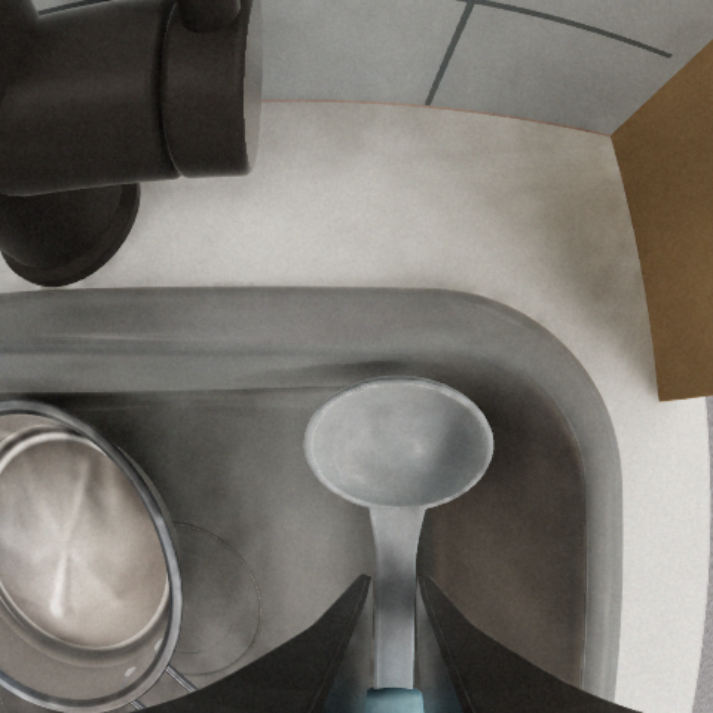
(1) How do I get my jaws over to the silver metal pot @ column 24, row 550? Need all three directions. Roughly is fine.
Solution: 13 centimetres left, 2 centimetres down and 1 centimetre forward
